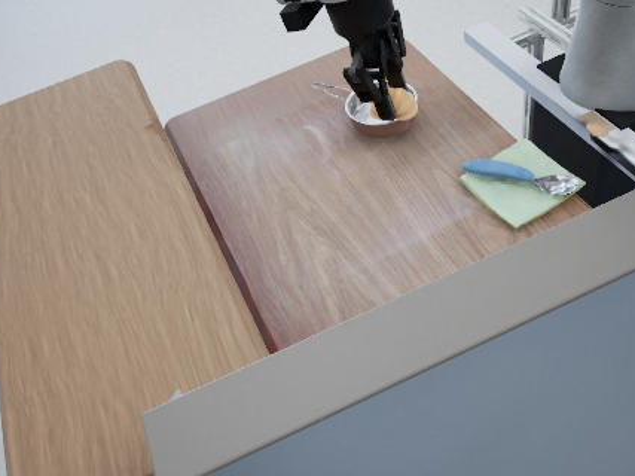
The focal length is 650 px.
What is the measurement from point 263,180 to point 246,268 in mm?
149

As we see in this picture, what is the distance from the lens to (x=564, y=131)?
89.1 centimetres

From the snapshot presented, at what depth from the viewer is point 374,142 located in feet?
2.878

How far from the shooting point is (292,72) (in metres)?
1.023

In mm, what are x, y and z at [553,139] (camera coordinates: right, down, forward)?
(341, -143, 924)

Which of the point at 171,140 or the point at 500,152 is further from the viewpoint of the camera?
the point at 171,140

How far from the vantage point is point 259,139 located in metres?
0.927

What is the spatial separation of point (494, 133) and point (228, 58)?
1.605 m

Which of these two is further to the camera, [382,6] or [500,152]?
[500,152]

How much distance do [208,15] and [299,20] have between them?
1.903 meters

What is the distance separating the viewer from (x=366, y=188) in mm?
821

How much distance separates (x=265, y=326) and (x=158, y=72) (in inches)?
70.89

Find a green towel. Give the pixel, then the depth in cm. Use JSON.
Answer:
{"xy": [521, 207], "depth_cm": 74.3}

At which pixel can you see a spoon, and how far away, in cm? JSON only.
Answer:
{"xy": [519, 174], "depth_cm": 75.6}

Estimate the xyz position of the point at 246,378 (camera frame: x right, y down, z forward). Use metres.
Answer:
(-0.045, 0.089, 0.411)

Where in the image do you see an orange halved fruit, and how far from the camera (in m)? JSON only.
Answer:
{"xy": [405, 106], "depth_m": 0.817}

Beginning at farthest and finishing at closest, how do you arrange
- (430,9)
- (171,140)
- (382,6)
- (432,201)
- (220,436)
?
(430,9), (171,140), (432,201), (382,6), (220,436)

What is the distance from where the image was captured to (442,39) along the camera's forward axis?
2.117 meters

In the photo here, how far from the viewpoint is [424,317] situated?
41.7cm

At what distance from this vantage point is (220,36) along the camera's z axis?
238.4cm
